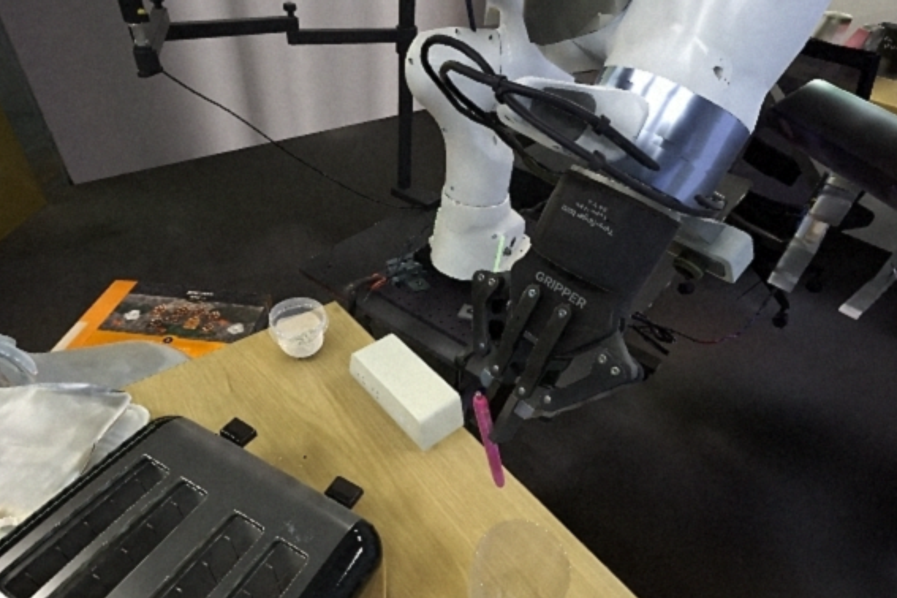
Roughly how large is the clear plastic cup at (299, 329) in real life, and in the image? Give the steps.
True span ≈ 10.1 cm
Edge pixels: (299, 297), (299, 357)
Span in the image = 357 - 297 = 60 px
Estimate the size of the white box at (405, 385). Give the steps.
True span ≈ 18.7 cm
Edge pixels: (367, 344), (450, 433)
Span in the image = √((450 - 367)² + (433 - 344)²) = 122 px
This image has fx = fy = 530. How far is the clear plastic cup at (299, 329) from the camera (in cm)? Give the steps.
Distance = focal length · true span / span in the image = 530 · 10.1 / 60 = 89.2 cm
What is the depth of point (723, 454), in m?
1.71
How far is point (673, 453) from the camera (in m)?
1.70
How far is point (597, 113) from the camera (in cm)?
26.1
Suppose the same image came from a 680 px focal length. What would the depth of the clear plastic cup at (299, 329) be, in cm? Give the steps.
Distance = focal length · true span / span in the image = 680 · 10.1 / 60 = 114.5 cm
